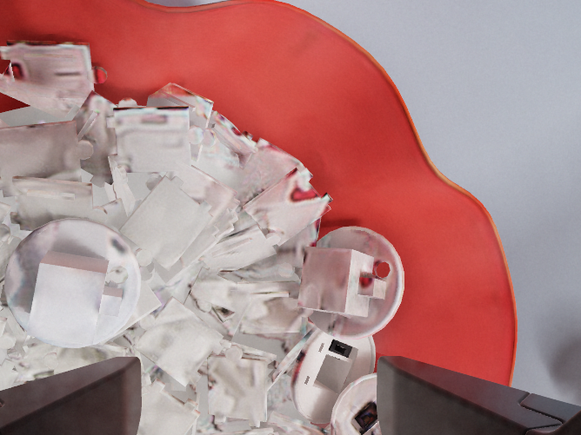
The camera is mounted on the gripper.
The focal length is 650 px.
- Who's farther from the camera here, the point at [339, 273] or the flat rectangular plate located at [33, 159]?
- The point at [339, 273]
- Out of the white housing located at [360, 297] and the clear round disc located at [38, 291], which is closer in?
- The clear round disc
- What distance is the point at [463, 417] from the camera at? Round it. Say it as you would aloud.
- Eight centimetres
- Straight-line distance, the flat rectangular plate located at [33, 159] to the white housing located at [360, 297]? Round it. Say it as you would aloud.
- Nine centimetres
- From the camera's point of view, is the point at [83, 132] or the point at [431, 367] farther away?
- The point at [83, 132]
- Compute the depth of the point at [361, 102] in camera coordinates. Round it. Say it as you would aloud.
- Seventeen centimetres
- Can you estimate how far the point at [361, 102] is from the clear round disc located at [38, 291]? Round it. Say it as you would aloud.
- Nine centimetres
